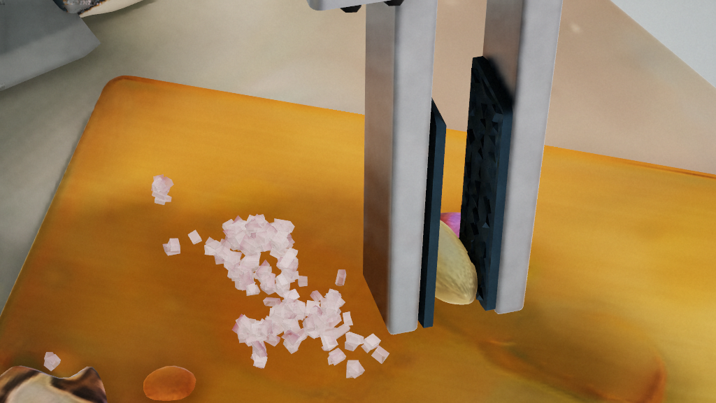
Which is the far one, the surface at (525, 239) or the surface at (167, 266)? Answer: surface at (167, 266)
How far off is the surface at (73, 397) from whoever took this picture, in centimetres? Roughly is fine. Just the number. Answer: 57
How far is the surface at (662, 331) from me, looking through this camera, in centimetres? Roughly is fine. Just the number. Answer: 59
How much is the distance from the surface at (69, 22) to the surface at (167, 266), in centimetres? Roughly is fine. Just the number. Answer: 11
Quick one: depth of the surface at (69, 22), in centimetres? Roughly is fine. Just the number. Answer: 69
